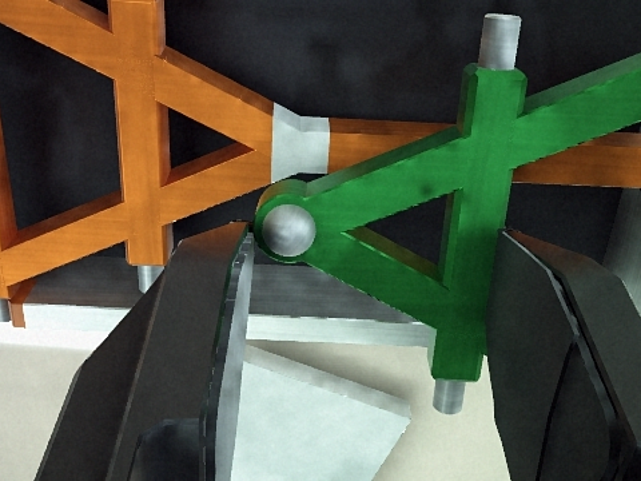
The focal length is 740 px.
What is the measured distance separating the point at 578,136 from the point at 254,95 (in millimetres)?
56

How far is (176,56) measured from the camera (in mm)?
126

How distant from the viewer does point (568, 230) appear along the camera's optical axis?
0.159 m

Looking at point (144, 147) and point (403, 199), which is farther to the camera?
point (144, 147)

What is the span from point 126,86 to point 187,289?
0.056 meters

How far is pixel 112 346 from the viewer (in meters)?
0.081

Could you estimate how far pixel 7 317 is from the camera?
5.79 inches

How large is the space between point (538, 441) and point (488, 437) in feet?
0.385

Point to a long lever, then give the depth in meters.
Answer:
[139, 119], 0.127 meters

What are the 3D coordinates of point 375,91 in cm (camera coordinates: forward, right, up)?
(14.4, 1.1, 2.9)

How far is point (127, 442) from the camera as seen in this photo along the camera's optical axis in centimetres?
6.2

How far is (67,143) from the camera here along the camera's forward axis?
0.149 meters

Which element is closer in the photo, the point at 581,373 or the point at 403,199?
the point at 581,373

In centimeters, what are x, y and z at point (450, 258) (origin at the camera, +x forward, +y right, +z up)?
(11.1, 2.0, -0.3)

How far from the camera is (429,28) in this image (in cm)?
13.8

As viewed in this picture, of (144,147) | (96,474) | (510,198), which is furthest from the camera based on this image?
(510,198)

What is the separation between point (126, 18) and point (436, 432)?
132 mm

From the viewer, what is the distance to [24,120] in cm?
14.7
